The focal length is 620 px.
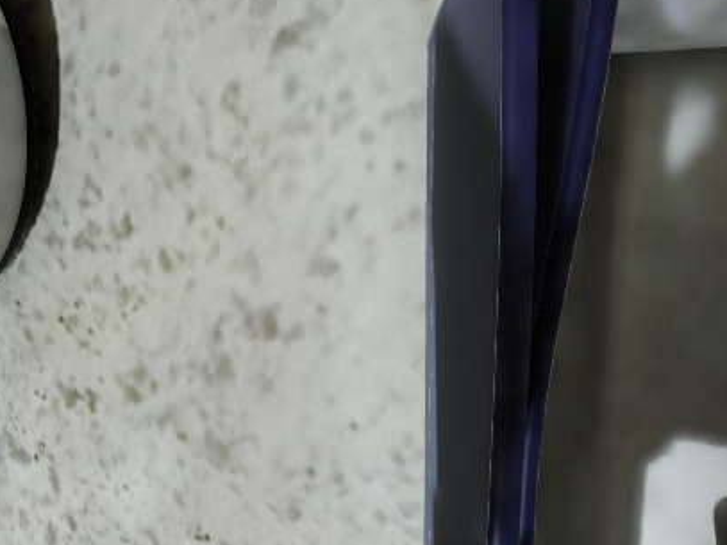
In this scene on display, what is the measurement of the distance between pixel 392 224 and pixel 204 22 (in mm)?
64

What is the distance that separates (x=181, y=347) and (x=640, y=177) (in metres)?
0.12

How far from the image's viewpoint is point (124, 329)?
0.550 feet

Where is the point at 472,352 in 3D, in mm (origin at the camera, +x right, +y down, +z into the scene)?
(10, 7, 56)

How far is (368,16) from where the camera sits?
118 mm

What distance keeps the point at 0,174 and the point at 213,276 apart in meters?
0.06

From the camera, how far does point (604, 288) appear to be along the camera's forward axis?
0.300ft

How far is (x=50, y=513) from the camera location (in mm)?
198

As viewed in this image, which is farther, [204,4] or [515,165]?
[204,4]

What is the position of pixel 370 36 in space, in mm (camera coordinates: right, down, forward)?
(2, -45, 118)

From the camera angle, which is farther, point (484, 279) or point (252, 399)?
point (252, 399)

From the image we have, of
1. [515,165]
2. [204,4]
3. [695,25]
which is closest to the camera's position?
[515,165]

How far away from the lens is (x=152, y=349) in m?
0.16

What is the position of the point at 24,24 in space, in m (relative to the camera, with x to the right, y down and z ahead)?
(-0.091, -0.067, 0.170)

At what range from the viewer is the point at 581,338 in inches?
3.69

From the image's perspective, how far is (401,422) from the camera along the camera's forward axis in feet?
0.42

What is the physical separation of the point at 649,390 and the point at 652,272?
1.8 centimetres

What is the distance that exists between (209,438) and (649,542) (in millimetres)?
104

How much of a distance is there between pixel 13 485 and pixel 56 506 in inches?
0.87

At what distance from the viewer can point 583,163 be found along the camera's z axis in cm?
4.4

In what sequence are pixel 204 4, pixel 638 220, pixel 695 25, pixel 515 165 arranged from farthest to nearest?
pixel 204 4 > pixel 638 220 > pixel 695 25 > pixel 515 165

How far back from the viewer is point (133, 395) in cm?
17.0

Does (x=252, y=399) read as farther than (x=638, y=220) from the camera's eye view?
Yes
